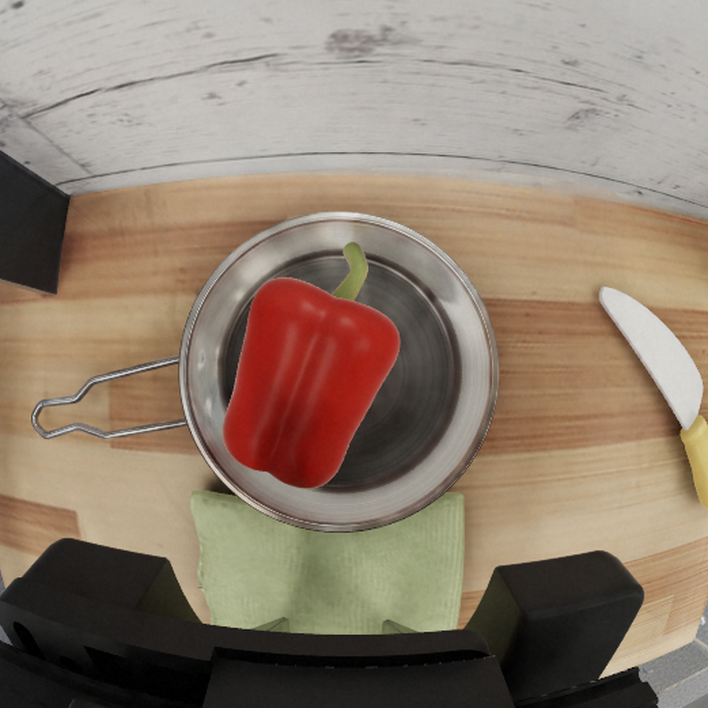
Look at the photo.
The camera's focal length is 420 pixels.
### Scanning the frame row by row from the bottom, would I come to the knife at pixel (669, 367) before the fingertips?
No.

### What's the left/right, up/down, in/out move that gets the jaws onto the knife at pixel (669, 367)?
The knife at pixel (669, 367) is 147 mm right, 92 mm up and 30 mm forward.

